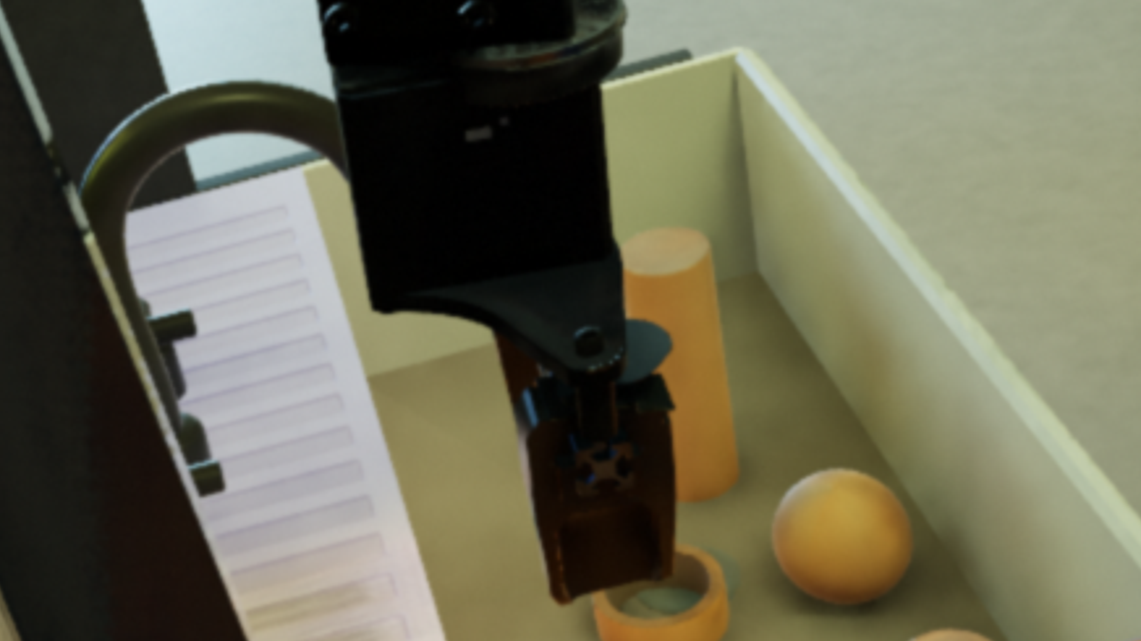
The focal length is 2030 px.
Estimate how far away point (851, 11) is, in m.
1.94
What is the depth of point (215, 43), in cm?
221.0
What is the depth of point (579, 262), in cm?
38.2
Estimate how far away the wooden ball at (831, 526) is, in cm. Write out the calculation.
Actual size ~ 4.1 cm
Edge pixels: (793, 488), (892, 587)
Size in the image = sqrt((892 - 793)**2 + (587 - 488)**2) = 140 px
Depth = focal length * actual size / size in the image = 2030 * 4.1 / 140 = 59.5 cm
